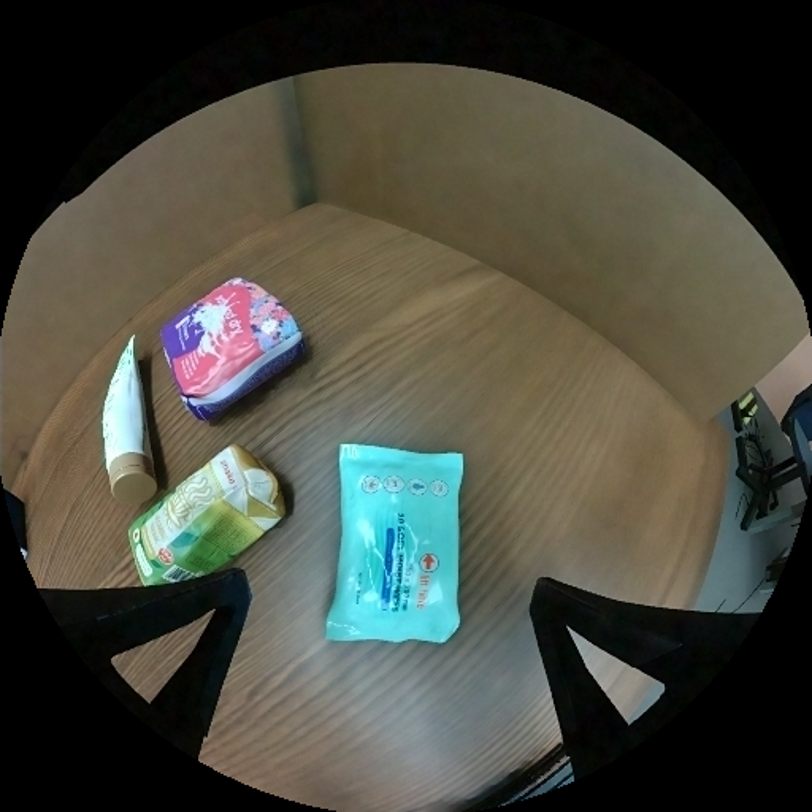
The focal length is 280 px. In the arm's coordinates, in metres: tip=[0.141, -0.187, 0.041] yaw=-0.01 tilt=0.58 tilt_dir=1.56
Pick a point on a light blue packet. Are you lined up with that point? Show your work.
Light blue packet: pixel (376, 554)
Where the gripper would land: (395, 579)
Gap right in the image: about -0.011 m
Gap up in the image: about 0.015 m
Image right, in the arm's axes = (cos(yaw), sin(yaw)) = (cos(-0.01), sin(-0.01)) = (1.000, -0.010)
Image up, in the arm's axes = (-sin(yaw), cos(yaw)) = (0.010, 1.000)
Move = gap right * image right + gap up * image up = -0.011 * (1.000, -0.010) + 0.015 * (0.010, 1.000) = (-0.011, 0.015) m
Goal = tip + move = (0.141, -0.187) + (-0.011, 0.015) = (0.130, -0.172) m
Distance to move = sqrt((-0.011)^2 + 0.015^2) = 0.019 m
Lined up (within 0.02 m)? 0.019 < 0.02, so yes
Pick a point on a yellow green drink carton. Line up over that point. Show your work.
Yellow green drink carton: pixel (237, 511)
Where the gripper would land: (395, 579)
Gap right in the image: about -0.105 m
Gap up in the image: about 0.032 m
Image right, in the arm's axes = (cos(yaw), sin(yaw)) = (cos(-0.01), sin(-0.01)) = (1.000, -0.010)
Image up, in the arm's axes = (-sin(yaw), cos(yaw)) = (0.010, 1.000)
Move = gap right * image right + gap up * image up = -0.105 * (1.000, -0.010) + 0.032 * (0.010, 1.000) = (-0.105, 0.033) m
Goal = tip + move = (0.141, -0.187) + (-0.105, 0.033) = (0.036, -0.154) m
Distance to move = sqrt((-0.105)^2 + 0.033^2) = 0.110 m
Lined up before moving (within 0.02 m)? 0.110 >= 0.02, so no
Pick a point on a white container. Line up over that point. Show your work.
White container: pixel (134, 479)
Where the gripper would land: (395, 579)
Gap right in the image: about -0.216 m
Gap up in the image: about 0.037 m
Image right, in the arm's axes = (cos(yaw), sin(yaw)) = (cos(-0.01), sin(-0.01)) = (1.000, -0.010)
Image up, in the arm's axes = (-sin(yaw), cos(yaw)) = (0.010, 1.000)
Move = gap right * image right + gap up * image up = -0.216 * (1.000, -0.010) + 0.037 * (0.010, 1.000) = (-0.216, 0.039) m
Goal = tip + move = (0.141, -0.187) + (-0.216, 0.039) = (-0.075, -0.148) m
Distance to move = sqrt((-0.216)^2 + 0.039^2) = 0.219 m
Lined up before moving (within 0.02 m)? 0.219 >= 0.02, so no
